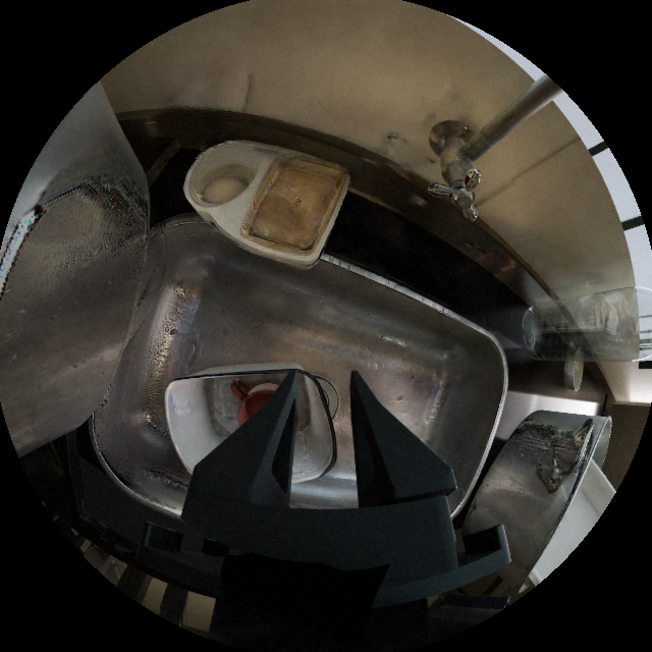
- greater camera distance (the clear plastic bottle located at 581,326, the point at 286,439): the clear plastic bottle located at 581,326
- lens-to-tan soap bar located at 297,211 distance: 21 centimeters
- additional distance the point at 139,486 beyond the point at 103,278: 7 centimeters
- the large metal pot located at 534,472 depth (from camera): 19 centimeters
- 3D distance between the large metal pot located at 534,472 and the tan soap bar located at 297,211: 48 centimeters
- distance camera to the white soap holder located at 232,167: 21 centimeters
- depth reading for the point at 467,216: 14 centimeters
